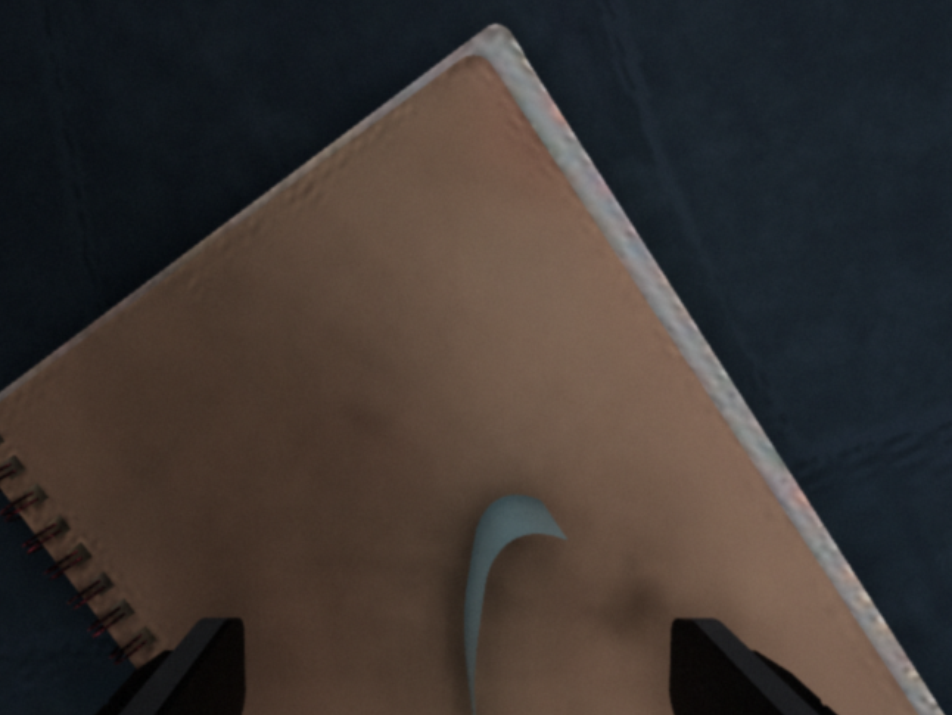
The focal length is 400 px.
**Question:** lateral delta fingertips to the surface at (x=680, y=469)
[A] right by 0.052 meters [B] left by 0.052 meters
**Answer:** A

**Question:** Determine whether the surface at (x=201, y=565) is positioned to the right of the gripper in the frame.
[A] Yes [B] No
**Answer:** B

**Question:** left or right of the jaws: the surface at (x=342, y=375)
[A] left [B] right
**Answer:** A

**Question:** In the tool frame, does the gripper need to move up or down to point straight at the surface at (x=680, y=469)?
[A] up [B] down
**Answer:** A

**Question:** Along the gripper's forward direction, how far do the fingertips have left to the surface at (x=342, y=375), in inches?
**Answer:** 0.4 inches

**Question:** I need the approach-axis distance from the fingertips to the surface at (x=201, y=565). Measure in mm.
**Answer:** 9 millimeters

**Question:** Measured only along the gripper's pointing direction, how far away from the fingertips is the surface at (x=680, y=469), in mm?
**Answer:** 9 millimeters

